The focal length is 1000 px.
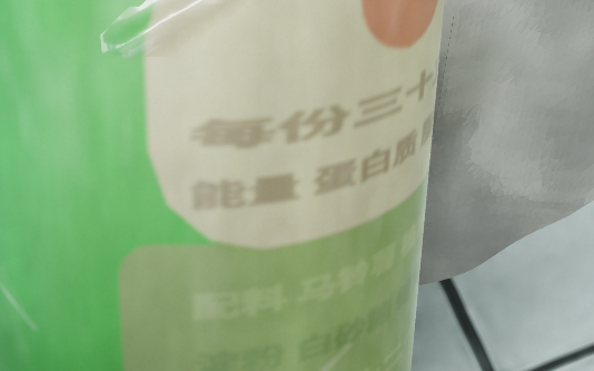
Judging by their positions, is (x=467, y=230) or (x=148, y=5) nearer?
(x=148, y=5)

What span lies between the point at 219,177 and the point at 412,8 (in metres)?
0.029

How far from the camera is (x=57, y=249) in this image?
11.3cm

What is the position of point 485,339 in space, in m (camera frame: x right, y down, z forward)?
(0.037, 0.030, 0.196)

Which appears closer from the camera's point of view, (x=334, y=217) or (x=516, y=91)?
(x=334, y=217)

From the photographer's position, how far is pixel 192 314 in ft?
0.374

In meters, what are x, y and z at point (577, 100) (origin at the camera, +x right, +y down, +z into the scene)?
(0.049, -0.015, 0.177)

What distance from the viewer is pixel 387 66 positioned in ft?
0.371

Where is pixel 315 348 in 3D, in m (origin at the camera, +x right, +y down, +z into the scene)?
(0.002, 0.020, 0.122)

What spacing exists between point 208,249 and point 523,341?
0.340 ft

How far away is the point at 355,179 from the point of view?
116mm

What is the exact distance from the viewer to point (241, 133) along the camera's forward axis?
106 millimetres

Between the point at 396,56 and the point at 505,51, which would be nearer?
the point at 396,56

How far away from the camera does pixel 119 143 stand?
0.105 metres

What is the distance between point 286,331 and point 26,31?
0.045 meters

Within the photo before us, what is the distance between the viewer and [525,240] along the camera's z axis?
18.9 cm

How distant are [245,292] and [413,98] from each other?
3.1 centimetres

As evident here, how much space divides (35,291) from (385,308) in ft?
0.145

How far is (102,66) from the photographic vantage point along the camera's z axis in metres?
0.102

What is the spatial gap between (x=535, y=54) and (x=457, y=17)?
15 mm

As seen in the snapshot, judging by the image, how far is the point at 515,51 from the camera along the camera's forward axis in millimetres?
173
